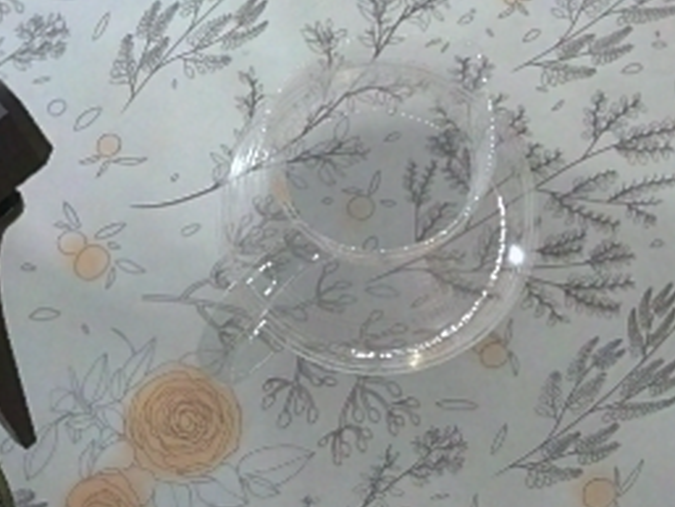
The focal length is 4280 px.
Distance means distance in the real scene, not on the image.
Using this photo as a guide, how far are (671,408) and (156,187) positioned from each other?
7.57 inches

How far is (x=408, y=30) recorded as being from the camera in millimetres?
1491

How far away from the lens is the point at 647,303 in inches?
57.52

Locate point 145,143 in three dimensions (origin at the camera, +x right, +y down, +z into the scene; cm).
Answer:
(-6.6, -3.8, 147.9)

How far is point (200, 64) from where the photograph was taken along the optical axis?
1.488 m

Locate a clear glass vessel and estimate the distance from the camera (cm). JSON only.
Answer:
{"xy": [366, 164], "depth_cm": 147.3}

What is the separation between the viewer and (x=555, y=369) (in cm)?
145.4

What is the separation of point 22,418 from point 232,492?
289 mm

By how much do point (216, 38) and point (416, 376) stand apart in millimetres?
140

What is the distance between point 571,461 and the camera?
1.444m

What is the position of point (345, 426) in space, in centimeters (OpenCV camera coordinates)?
(0.3, 5.9, 144.8)

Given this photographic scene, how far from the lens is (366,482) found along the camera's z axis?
1.443m

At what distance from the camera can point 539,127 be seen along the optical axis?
1.480m

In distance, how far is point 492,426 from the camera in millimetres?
1448
